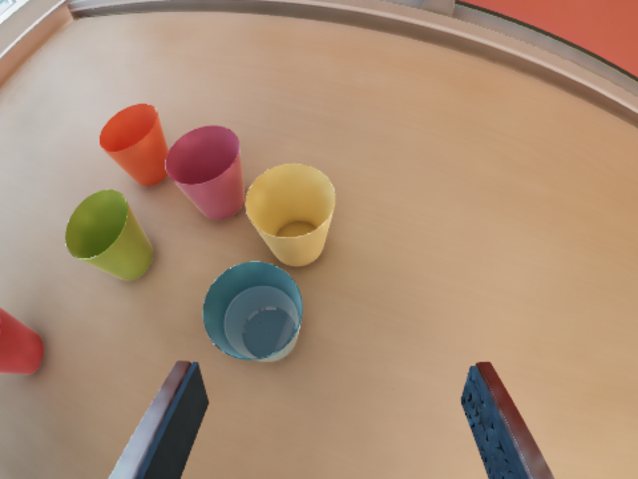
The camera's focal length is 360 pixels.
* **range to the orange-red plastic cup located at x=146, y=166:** 38.1 cm
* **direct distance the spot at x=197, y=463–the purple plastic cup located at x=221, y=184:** 26.0 cm
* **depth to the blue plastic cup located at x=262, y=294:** 30.1 cm
